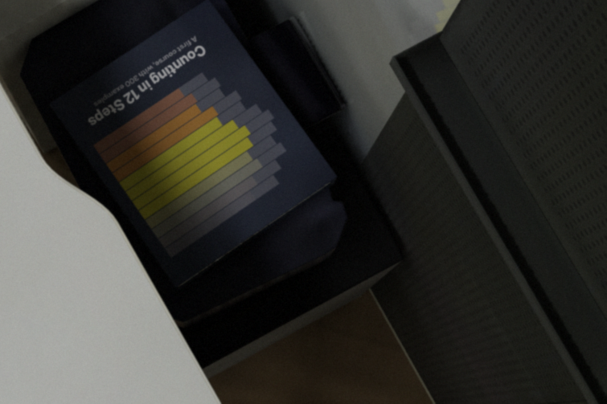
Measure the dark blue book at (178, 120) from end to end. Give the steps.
Actual span ≈ 23.8 cm
Edges: (130, 50), (258, 235)
Apparent span = √((258 − 130)² + (235 − 50)²) = 225 px
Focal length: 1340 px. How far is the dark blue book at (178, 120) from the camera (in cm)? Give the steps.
Depth = focal length × actual span ÷ apparent span = 1340 × 23.8 ÷ 225 = 141.7 cm
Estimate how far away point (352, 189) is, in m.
1.512
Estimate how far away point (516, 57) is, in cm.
89.8
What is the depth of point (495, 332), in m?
1.326
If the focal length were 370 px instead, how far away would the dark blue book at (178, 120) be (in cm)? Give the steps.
Depth = focal length × actual span ÷ apparent span = 370 × 23.8 ÷ 225 = 39.1 cm
